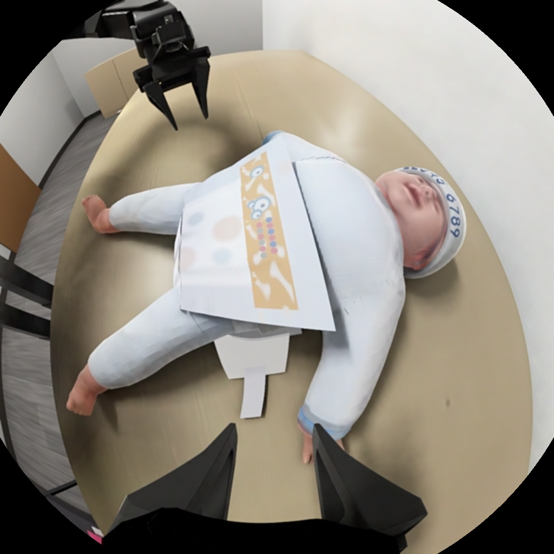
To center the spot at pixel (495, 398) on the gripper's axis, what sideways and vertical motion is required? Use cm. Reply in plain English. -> The in-plane displacement from the gripper axis to the spot at pixel (495, 398) amounts to 34.5 cm right and 11.8 cm down.
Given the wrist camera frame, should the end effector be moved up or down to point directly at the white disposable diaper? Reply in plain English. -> To face the white disposable diaper head-on, the arm should shift in its camera frame up.
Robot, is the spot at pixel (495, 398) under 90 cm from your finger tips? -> Yes.
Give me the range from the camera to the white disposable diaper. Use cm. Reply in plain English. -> The estimated depth of the white disposable diaper from the camera is 14.9 cm.
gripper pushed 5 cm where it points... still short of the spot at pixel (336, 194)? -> Yes.
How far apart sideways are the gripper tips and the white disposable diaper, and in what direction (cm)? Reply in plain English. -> The left-right offset of the white disposable diaper with respect to the end effector is 0.4 cm left.
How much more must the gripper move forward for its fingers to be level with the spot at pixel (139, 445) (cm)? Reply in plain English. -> In the gripper's forward direction, the gap from the tips to the spot at pixel (139, 445) measures 5.0 cm.
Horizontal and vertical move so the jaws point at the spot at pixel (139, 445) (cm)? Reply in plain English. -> Aiming the tool tip at the spot at pixel (139, 445) without moving forward requires 16.3 cm left and 12.7 cm down.
